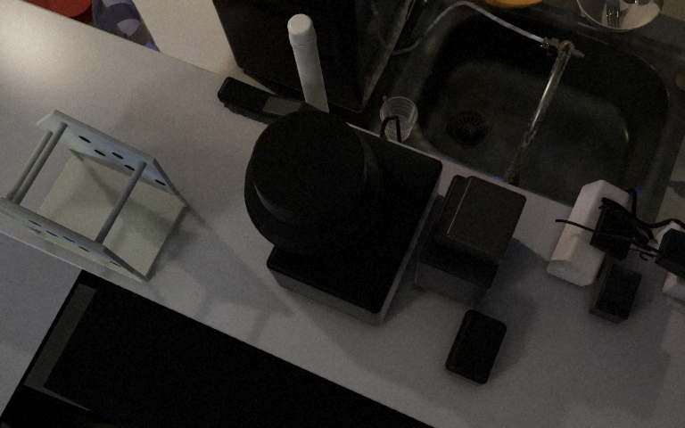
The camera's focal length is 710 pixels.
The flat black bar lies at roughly 112.7 centimetres from the camera.
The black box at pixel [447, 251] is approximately 10.5 centimetres in width.
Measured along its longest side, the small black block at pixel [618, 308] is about 7.8 centimetres.
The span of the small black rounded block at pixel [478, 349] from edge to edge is 6.0 centimetres.
